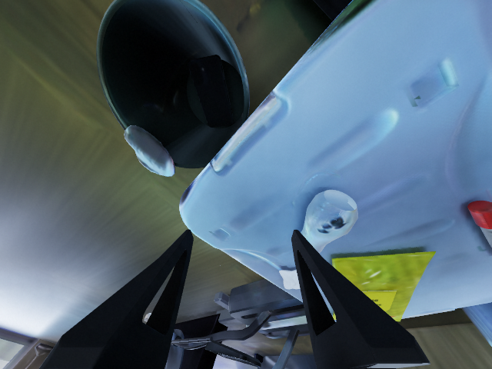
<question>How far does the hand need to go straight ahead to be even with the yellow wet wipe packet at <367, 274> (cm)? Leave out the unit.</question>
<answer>3.8</answer>
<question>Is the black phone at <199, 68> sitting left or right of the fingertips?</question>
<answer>left</answer>
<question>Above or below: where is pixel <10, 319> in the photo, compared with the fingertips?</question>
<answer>Below.</answer>
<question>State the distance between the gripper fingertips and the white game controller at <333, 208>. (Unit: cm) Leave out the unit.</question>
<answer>10.8</answer>
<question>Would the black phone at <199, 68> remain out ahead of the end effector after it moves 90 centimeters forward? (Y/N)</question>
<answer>N.</answer>
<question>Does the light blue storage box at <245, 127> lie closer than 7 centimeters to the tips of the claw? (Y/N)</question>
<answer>N.</answer>
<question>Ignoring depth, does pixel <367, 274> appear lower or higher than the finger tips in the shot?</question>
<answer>Lower.</answer>
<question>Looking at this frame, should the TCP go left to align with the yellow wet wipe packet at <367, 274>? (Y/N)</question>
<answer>N.</answer>
